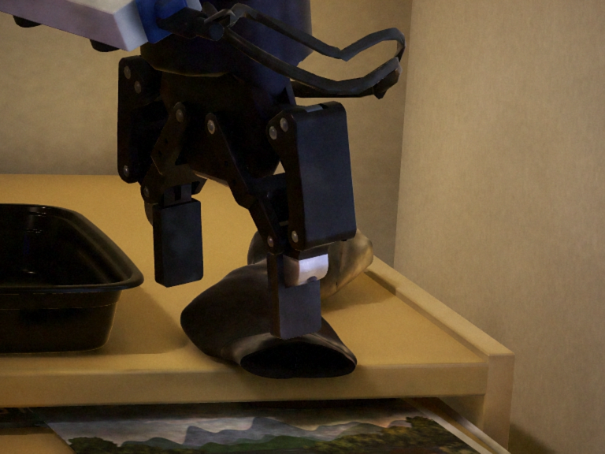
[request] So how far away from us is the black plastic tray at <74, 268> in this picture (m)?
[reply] 1.62 metres
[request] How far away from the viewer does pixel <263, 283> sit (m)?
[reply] 1.55 metres
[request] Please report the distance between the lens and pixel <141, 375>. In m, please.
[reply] 1.48 metres
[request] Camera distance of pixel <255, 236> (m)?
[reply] 1.67 metres
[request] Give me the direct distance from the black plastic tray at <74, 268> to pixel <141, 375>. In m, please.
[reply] 0.16 metres
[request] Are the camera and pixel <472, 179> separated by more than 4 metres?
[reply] No
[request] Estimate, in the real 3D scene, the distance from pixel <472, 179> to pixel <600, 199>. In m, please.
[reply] 0.25 metres
